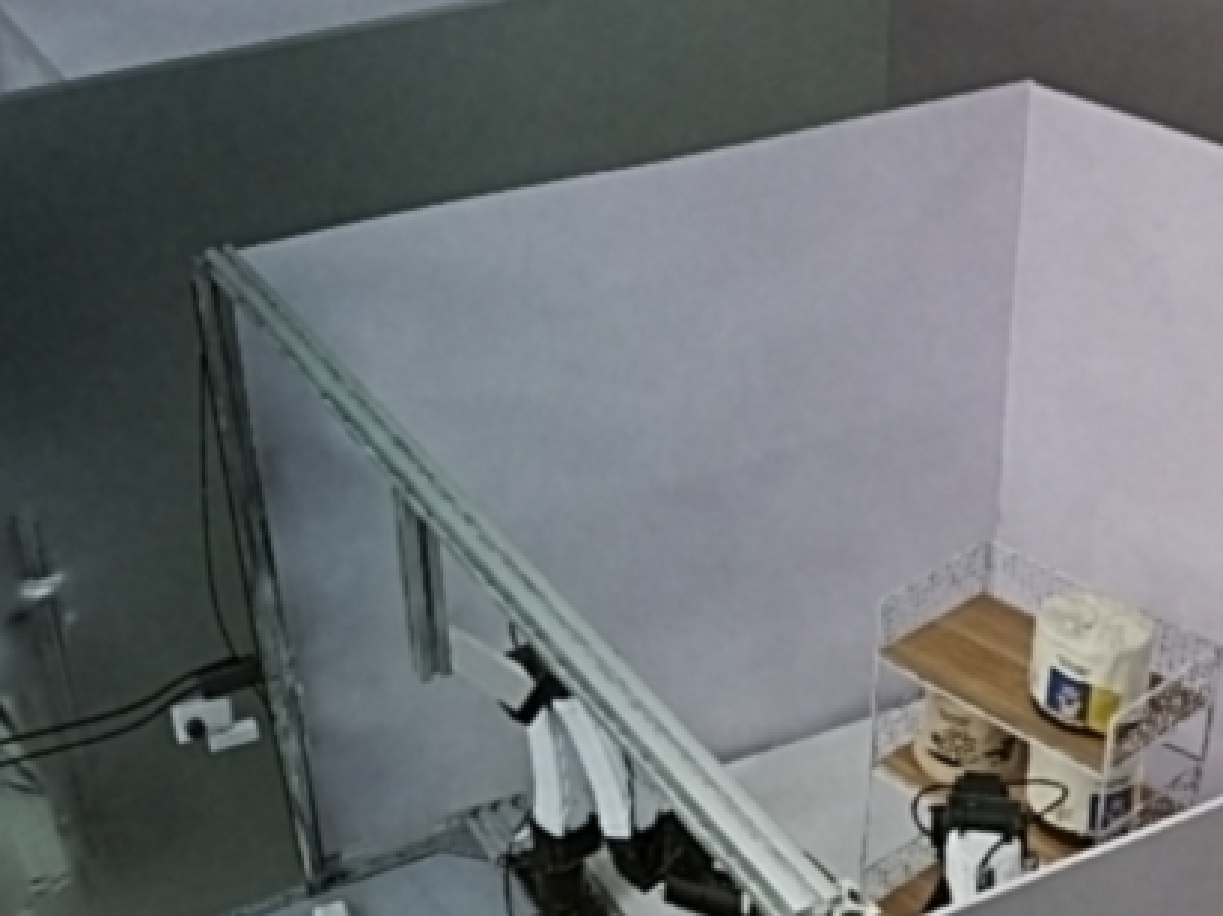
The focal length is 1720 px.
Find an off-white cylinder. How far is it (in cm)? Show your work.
Location: (1084, 661)
Edges: (1078, 734), (1101, 591)
Apparent size = √((1101 - 1078)² + (734 - 591)²) = 145 px
Real size ≈ 15.6 cm
Depth = focal length × real size / apparent size = 1720 × 15.6 / 145 = 185.0 cm
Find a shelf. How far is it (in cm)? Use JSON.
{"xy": [986, 629], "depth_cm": 202.5}
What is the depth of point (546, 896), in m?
2.228
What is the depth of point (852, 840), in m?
2.334
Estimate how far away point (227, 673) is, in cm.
217.3
